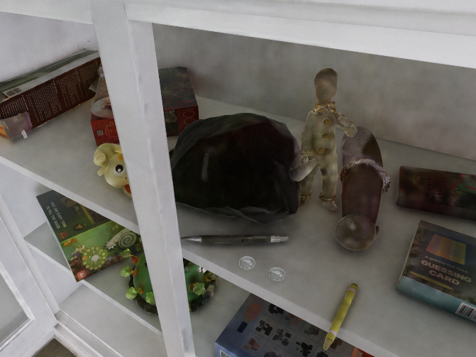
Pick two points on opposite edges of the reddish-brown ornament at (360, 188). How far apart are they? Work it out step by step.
Physical size ≈ 6.3 cm
Endpoints: (342, 187), (387, 190)
Apparent size = √((387 - 342)² + (190 - 187)²) = 45 px
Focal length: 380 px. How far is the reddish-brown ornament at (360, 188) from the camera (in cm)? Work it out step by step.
Distance = focal length · physical size / apparent size = 380 · 6.3 / 45 = 53.2 cm
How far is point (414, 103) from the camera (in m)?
0.599
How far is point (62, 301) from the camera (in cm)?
116.4
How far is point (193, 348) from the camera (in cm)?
66.3
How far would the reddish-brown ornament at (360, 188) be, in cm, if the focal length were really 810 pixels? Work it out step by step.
Distance = focal length · physical size / apparent size = 810 · 6.3 / 45 = 113.4 cm
